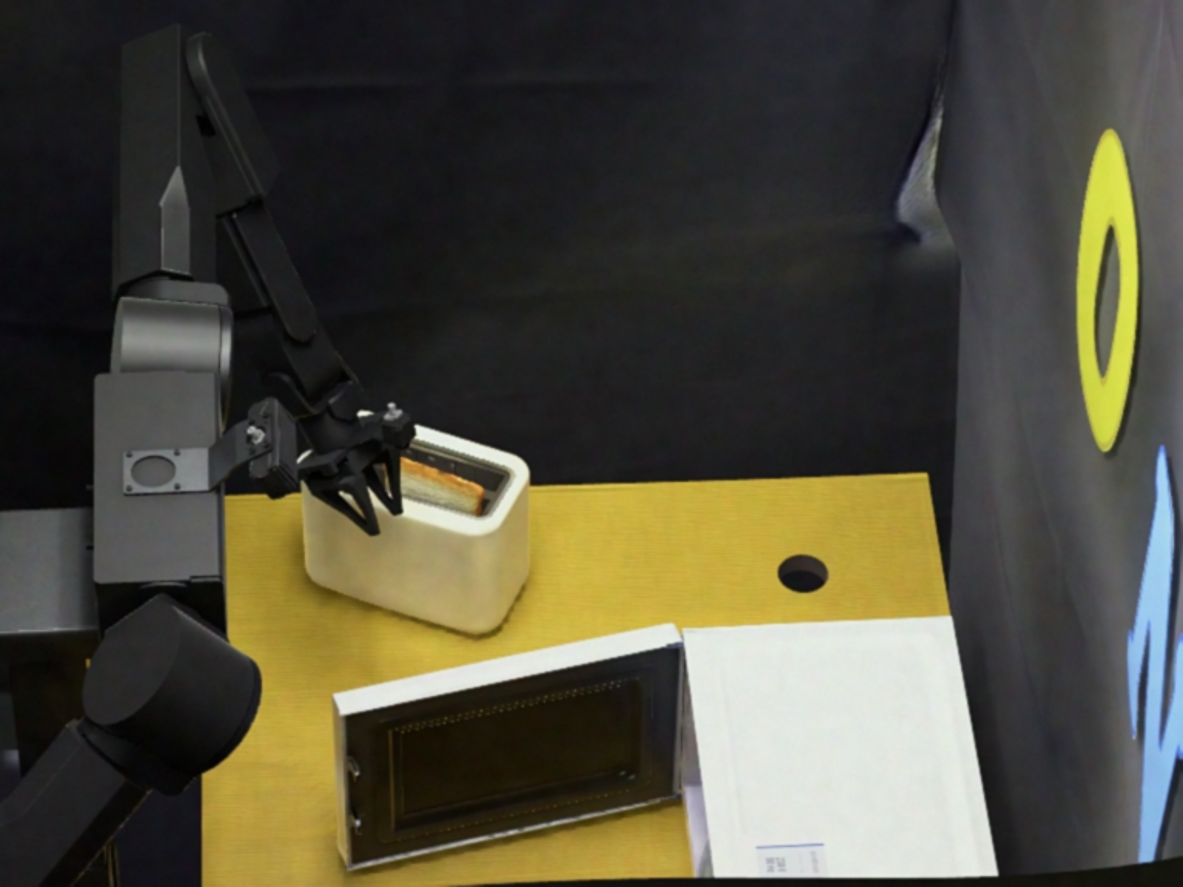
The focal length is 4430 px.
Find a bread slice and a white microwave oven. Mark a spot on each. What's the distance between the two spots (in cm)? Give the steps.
Bread slice: pixel (435, 487), depth ≈ 461.0 cm
White microwave oven: pixel (422, 764), depth ≈ 439.6 cm
Difference across the image ≈ 27.3 cm
Depth difference = 461.0 - 439.6 = 21.4 cm
Total distance = sqrt(difference across the image^2 + depth difference^2) = sqrt(27.3^2 + 21.4^2) = 34.7 cm
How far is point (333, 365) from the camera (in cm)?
443.6
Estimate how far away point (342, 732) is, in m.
4.315
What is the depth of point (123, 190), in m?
4.218
